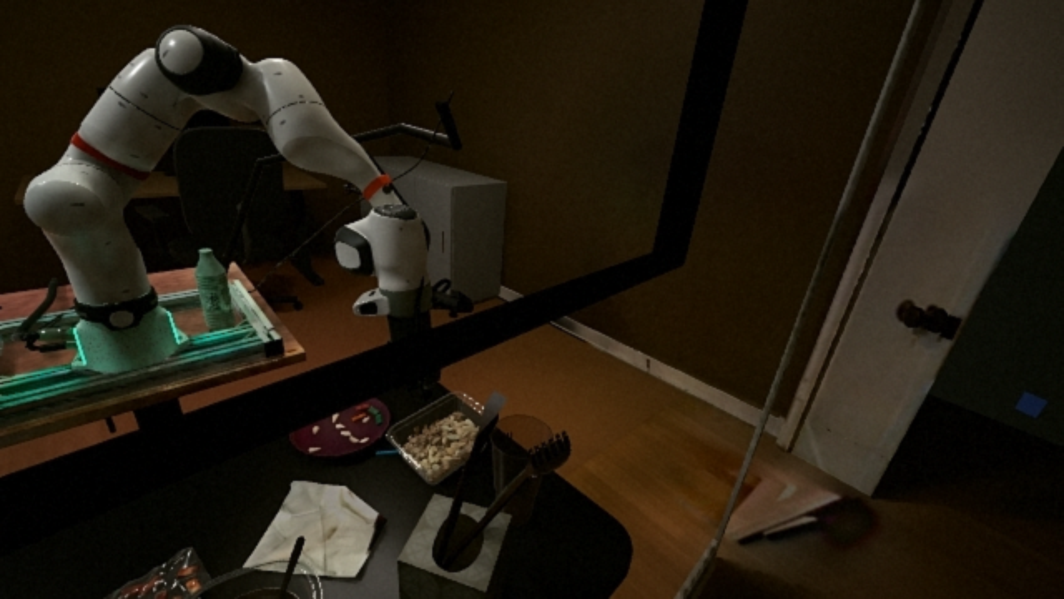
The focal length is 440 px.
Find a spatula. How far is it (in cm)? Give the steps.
Position in the image: (494, 398)
Edge pixels: (437, 552), (498, 394)
Span in the image = √((498 − 437)² + (552 − 394)²) = 169 px
Actual span ≈ 22.3 cm
Distance = focal length × actual span ÷ span in the image = 440 × 22.3 ÷ 169 = 58.1 cm
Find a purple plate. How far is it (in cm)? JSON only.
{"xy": [334, 438], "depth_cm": 88.6}
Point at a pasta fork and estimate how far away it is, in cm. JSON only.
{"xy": [541, 463], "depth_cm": 56.1}
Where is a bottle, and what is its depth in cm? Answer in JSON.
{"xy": [223, 310], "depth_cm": 109.8}
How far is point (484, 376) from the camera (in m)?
2.352
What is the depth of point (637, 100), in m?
2.196
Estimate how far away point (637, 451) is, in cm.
193.7
